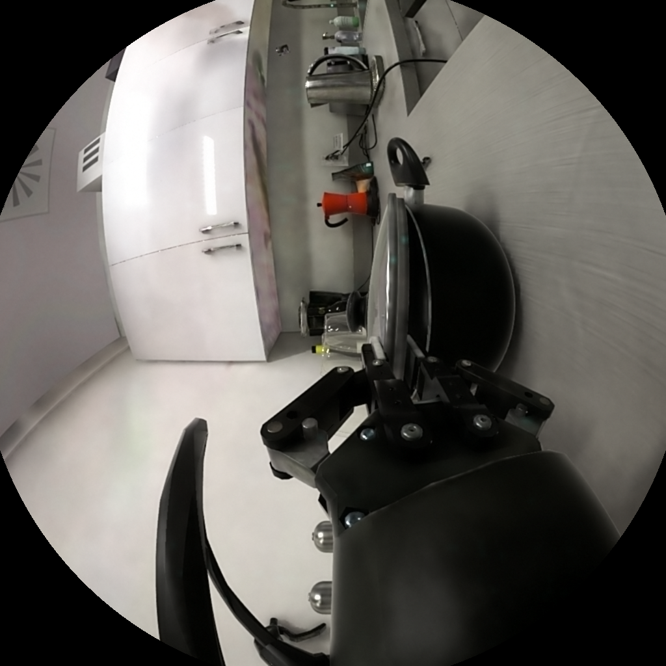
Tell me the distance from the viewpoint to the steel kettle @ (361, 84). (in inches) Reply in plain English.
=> The estimated depth of the steel kettle @ (361, 84) from the camera is 20 inches.
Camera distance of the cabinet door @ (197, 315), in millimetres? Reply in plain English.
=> In camera coordinates, the cabinet door @ (197, 315) has a depth of 911 millimetres.
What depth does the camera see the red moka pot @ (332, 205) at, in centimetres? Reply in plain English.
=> Measured from the camera, the red moka pot @ (332, 205) is 87 centimetres away.
